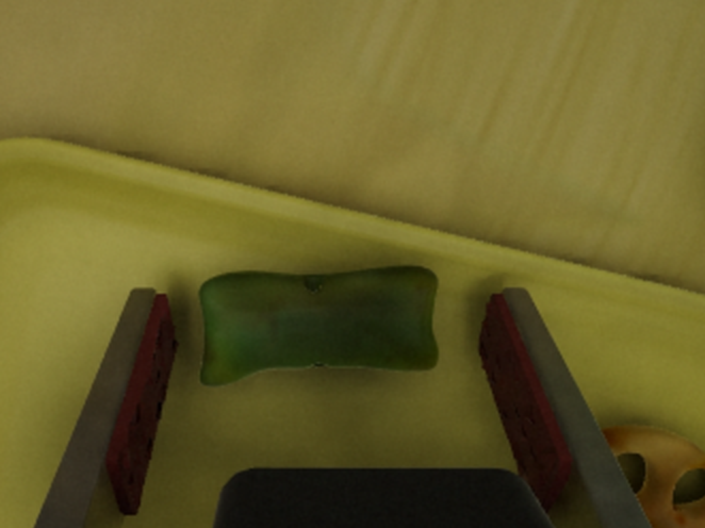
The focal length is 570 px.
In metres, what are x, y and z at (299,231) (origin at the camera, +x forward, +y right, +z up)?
(0.133, -0.013, 0.008)

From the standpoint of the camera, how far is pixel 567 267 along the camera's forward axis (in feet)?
0.444

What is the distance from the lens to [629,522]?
0.084 m

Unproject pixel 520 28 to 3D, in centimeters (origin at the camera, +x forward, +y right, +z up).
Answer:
(14.0, 4.0, 5.6)

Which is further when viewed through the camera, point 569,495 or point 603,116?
point 603,116

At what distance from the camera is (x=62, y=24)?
0.130m

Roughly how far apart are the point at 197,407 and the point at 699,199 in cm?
13.6

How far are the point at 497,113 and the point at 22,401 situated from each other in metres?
0.139

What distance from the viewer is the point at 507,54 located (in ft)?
0.460

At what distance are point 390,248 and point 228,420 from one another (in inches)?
2.39

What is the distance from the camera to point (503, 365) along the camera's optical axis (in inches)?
4.55

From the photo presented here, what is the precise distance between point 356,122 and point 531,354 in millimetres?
68

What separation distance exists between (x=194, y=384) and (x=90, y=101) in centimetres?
7.5

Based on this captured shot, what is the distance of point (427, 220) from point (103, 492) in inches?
3.69

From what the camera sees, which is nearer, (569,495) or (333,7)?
(569,495)

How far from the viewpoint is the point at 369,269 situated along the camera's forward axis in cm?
13.6

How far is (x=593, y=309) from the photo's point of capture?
5.61 inches

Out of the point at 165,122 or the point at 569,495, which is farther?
the point at 165,122

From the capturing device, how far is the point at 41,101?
133 millimetres

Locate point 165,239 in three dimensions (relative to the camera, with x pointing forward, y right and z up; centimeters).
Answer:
(13.7, -4.6, 0.6)

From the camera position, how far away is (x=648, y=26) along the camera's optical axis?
0.142 m
